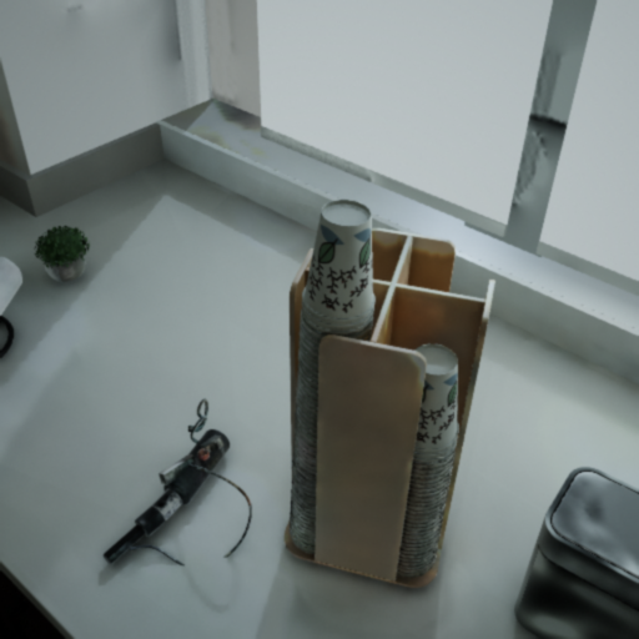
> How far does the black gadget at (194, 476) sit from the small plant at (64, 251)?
~67.0cm
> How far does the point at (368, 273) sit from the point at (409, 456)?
~24.5cm
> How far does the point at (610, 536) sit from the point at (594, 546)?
~2.8cm
